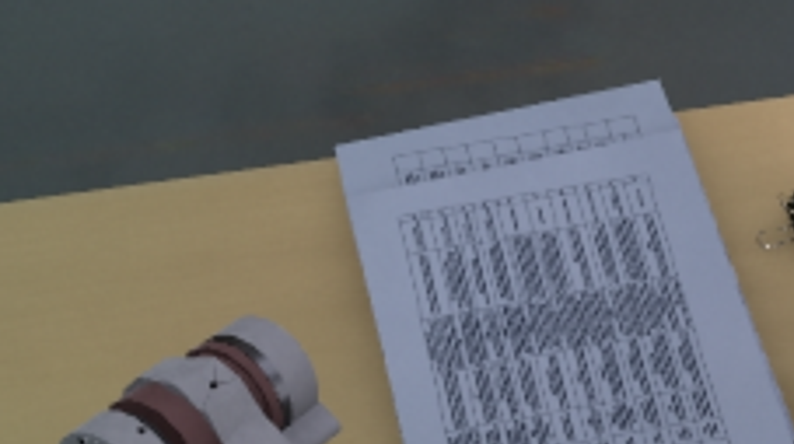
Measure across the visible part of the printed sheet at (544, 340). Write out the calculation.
Real size ≈ 21.5 cm
Opposite edges: (388, 377), (737, 296)
Apparent size = √((737 − 388)² + (377 − 296)²) = 358 px
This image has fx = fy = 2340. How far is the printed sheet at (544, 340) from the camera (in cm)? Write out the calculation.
Distance = focal length × real size / apparent size = 2340 × 21.5 / 358 = 140.5 cm
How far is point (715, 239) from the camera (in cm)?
144.9
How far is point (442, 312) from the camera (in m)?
1.41
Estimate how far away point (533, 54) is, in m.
1.99
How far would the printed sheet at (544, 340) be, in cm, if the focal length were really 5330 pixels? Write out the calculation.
Distance = focal length × real size / apparent size = 5330 × 21.5 / 358 = 320.1 cm
